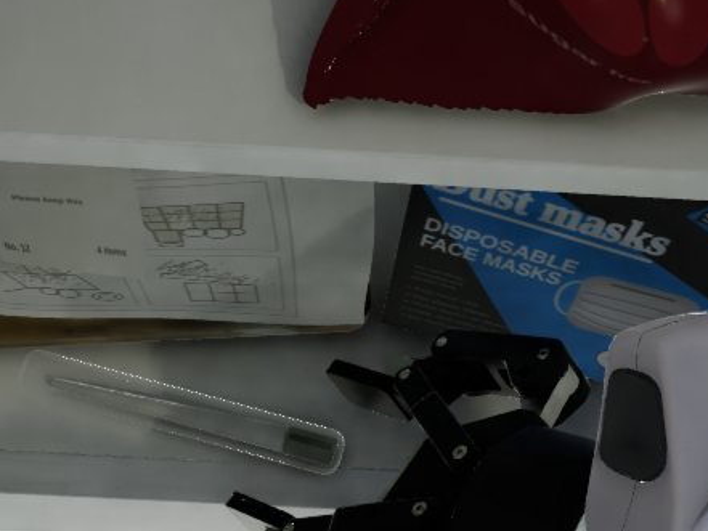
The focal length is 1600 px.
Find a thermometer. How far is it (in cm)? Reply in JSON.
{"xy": [222, 432], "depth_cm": 66.7}
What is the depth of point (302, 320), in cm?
67.5
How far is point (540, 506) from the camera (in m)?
0.500
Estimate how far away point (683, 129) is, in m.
0.454
